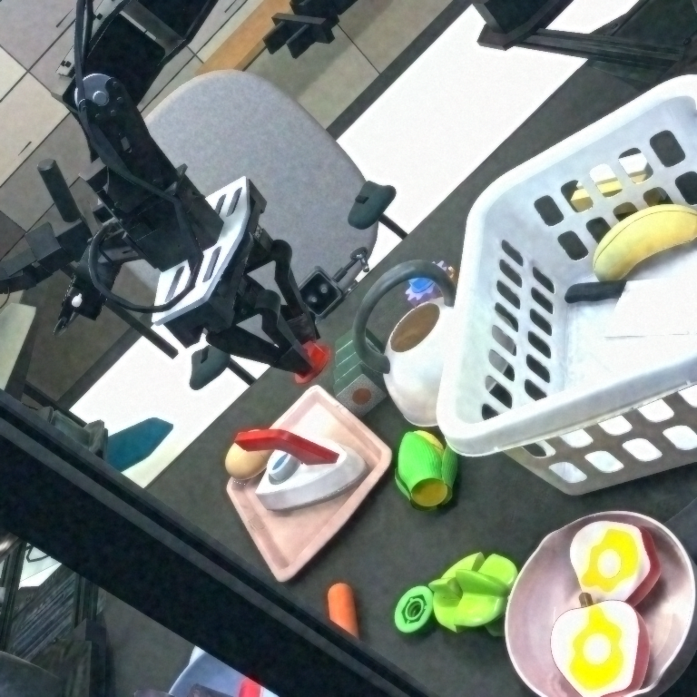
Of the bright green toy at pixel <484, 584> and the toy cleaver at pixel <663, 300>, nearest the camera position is the bright green toy.
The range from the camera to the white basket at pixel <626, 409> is 435 mm.
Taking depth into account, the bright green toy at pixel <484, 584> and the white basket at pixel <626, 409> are 144 mm apart.
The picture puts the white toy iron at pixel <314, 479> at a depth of 735 mm.
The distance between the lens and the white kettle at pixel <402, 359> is 687 mm.
